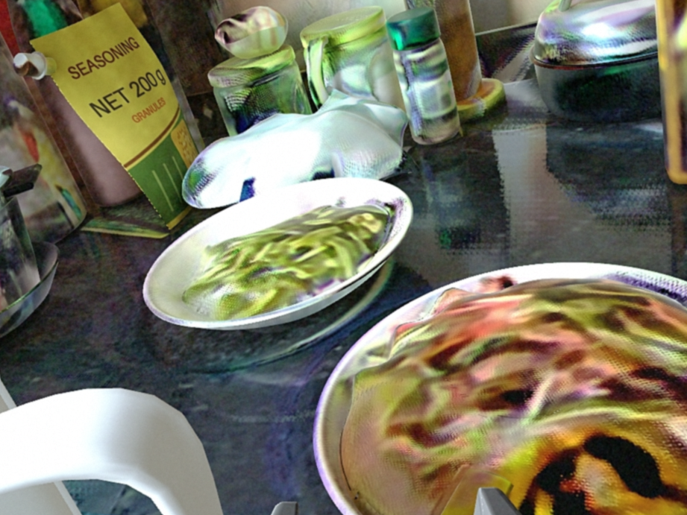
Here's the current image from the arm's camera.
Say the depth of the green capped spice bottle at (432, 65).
567 millimetres
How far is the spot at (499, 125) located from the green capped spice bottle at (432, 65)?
81 millimetres
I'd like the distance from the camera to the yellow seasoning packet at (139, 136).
605 millimetres
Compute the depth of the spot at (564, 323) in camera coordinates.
275 millimetres
